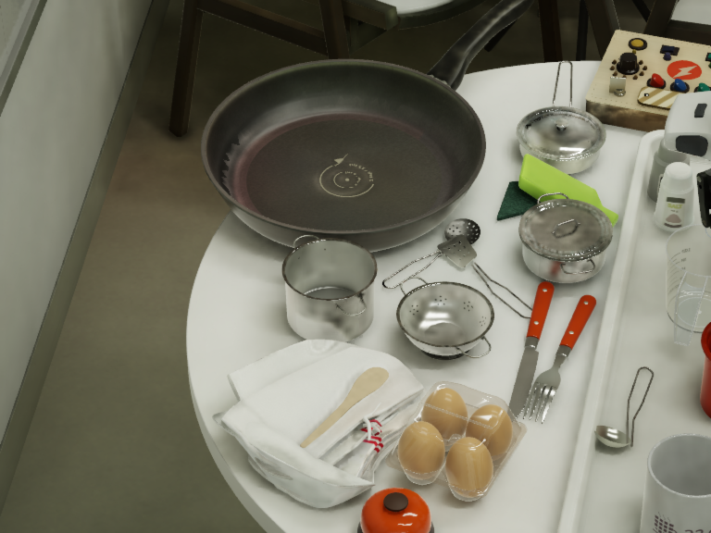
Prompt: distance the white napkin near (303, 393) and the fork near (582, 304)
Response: 0.3 m

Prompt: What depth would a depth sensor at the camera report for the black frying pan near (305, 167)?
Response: 2.5 m

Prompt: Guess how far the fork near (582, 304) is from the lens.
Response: 2.3 m

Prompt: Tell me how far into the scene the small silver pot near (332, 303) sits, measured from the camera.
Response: 2.2 m

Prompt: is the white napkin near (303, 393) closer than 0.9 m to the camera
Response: no

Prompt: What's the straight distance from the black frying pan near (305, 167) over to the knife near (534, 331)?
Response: 0.4 m

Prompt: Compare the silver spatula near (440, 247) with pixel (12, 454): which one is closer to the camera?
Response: the silver spatula near (440, 247)

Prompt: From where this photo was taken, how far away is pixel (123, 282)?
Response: 3.5 m

